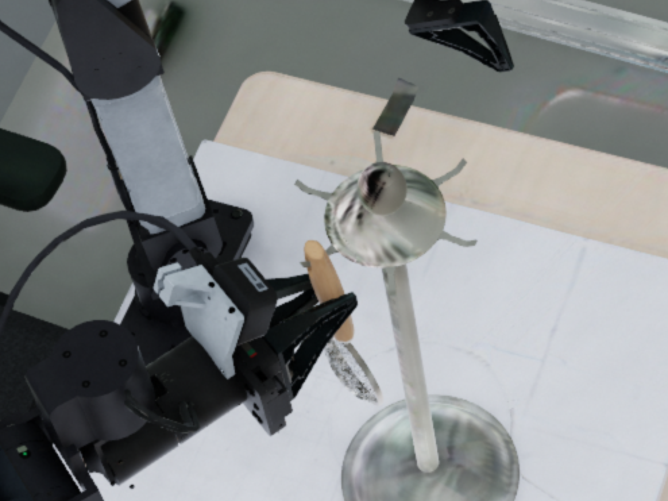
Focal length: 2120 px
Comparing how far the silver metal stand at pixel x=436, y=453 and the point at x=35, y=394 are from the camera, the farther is the silver metal stand at pixel x=436, y=453.
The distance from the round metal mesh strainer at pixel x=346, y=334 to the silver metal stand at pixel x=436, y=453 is 0.26 m.
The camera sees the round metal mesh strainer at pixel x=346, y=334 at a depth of 1.50 m.
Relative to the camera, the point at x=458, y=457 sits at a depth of 1.74 m.
